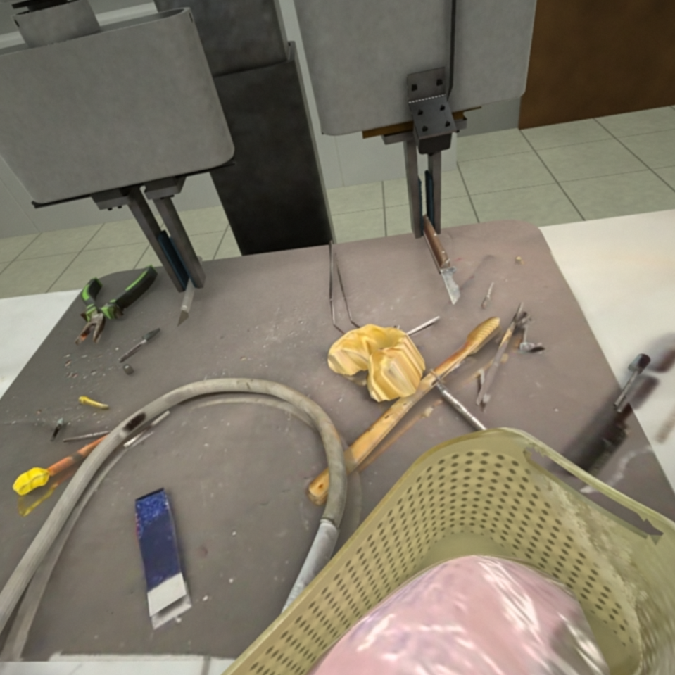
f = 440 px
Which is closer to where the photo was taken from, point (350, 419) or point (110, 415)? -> Point (350, 419).
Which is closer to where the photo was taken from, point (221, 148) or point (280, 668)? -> Point (280, 668).
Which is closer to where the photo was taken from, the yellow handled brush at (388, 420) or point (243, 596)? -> Point (243, 596).
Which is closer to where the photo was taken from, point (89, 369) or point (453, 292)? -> Point (453, 292).
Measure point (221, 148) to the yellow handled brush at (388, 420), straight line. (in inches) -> Approximately 9.2 in.
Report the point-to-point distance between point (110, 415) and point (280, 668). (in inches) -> Approximately 10.0 in.
